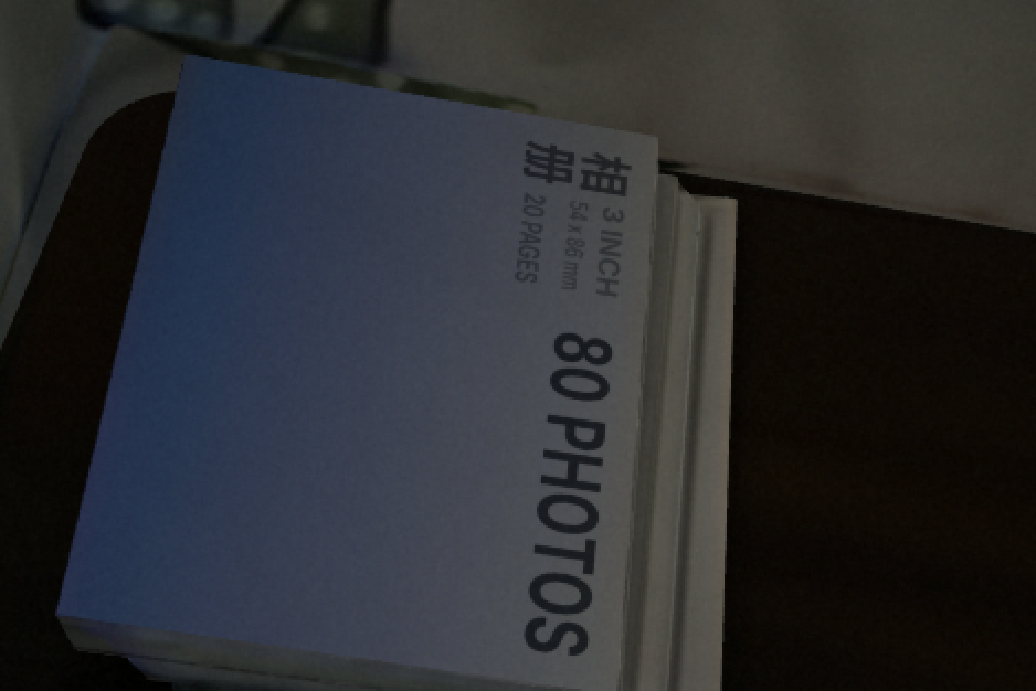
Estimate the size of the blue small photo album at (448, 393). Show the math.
Actual span ≈ 12.0 cm
Edges: (117, 350), (640, 419)
Span in the image = √((640 − 117)² + (419 − 350)²) = 528 px
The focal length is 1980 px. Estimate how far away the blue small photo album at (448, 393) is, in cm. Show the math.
Depth = focal length × actual span ÷ span in the image = 1980 × 12.0 ÷ 528 = 45.0 cm
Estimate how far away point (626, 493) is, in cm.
44.8
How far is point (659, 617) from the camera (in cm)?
44.9
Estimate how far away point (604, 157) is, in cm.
49.1
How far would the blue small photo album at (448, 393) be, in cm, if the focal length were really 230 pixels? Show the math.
Depth = focal length × actual span ÷ span in the image = 230 × 12.0 ÷ 528 = 5.2 cm
